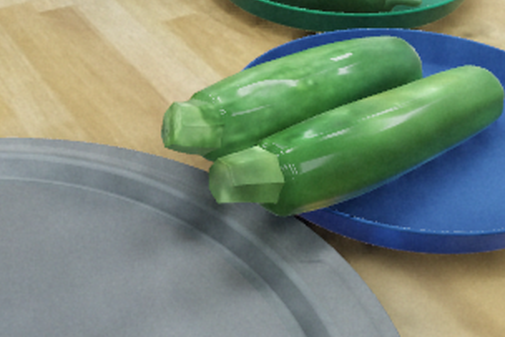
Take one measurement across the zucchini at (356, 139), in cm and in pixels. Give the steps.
Actual span ≈ 3.8 cm
Endpoints: (343, 106), (376, 189)
Span in pixels = sqrt((376 - 343)^2 + (189 - 106)^2) = 89 px
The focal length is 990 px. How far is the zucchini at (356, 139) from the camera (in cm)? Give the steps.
Depth = focal length * actual span / span in pixels = 990 * 3.8 / 89 = 42.3 cm
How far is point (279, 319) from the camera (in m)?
0.394
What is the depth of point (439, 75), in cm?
48.2
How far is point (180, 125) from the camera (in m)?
0.415
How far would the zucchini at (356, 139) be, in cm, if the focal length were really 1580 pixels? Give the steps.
Depth = focal length * actual span / span in pixels = 1580 * 3.8 / 89 = 67.5 cm
